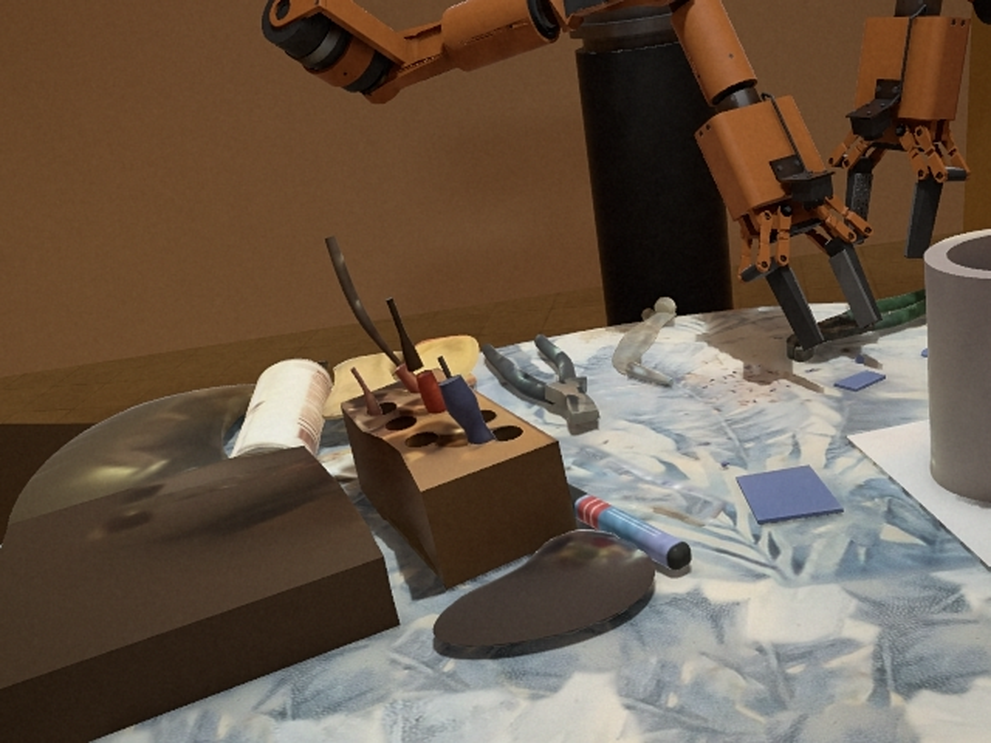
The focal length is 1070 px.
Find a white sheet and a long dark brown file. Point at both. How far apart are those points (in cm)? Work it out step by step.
White sheet: at (908, 460), depth ≈ 73.1 cm
Long dark brown file: at (346, 280), depth ≈ 76.4 cm
Difference in the image plane ≈ 40.8 cm
Depth difference = 76.4 − 73.1 = 3.3 cm
Total distance = √(difference in the image plane² + depth difference²) = √(40.8² + 3.3²) = 40.9 cm
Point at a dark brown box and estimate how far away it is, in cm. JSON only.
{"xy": [282, 565], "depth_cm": 63.2}
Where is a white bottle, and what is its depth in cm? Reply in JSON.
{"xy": [287, 424], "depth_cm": 82.8}
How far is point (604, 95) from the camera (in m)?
1.179
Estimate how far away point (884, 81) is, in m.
0.899
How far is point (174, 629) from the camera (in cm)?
58.5
